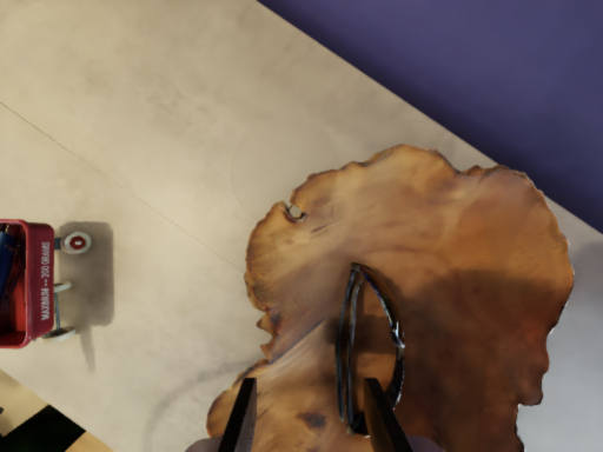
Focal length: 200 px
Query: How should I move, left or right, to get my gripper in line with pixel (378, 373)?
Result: Right
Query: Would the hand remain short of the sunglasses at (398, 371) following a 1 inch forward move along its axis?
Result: Yes
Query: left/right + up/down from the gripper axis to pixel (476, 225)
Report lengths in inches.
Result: 5.4 inches to the right / 3.5 inches up
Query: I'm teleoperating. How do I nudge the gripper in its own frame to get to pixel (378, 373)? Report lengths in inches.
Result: 2.6 inches to the right / 1.7 inches down / 2.8 inches forward
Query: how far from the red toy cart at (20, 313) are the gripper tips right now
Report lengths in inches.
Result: 10.1 inches
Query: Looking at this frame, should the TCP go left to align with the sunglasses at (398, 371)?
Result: No
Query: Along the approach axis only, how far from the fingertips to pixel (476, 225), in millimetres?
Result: 52 millimetres
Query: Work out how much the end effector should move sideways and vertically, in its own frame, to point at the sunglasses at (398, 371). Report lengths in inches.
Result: 2.7 inches to the right / 0.7 inches down
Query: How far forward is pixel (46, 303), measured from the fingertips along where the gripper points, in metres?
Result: 0.056 metres
